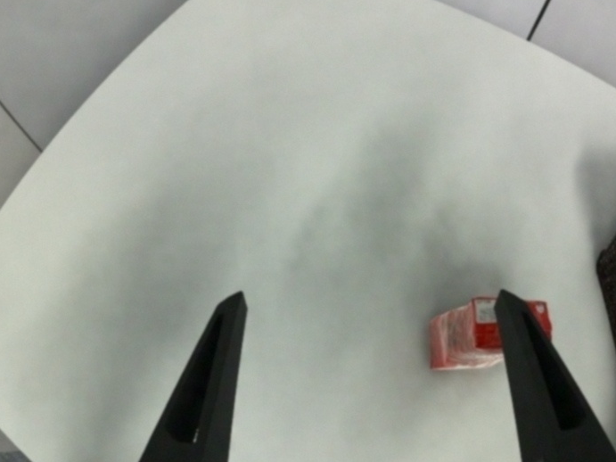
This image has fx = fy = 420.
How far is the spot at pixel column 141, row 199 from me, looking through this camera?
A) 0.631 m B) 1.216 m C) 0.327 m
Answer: C
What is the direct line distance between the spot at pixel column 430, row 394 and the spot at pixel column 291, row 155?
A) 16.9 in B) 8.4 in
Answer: B
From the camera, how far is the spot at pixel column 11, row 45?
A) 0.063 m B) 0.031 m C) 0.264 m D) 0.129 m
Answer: C
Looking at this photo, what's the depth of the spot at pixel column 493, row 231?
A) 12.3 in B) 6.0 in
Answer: A
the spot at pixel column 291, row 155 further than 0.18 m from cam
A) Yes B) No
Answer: A
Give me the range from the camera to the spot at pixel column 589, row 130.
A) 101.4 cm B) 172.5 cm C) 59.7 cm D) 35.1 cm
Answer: D
